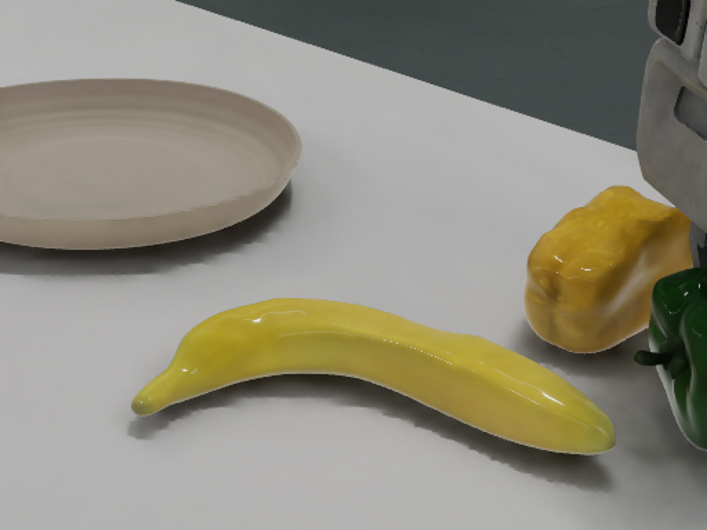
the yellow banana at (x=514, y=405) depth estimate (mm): 556
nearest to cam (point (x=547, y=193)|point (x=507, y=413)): point (x=507, y=413)
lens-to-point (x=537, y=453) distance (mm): 569
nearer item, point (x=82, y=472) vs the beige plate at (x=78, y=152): point (x=82, y=472)
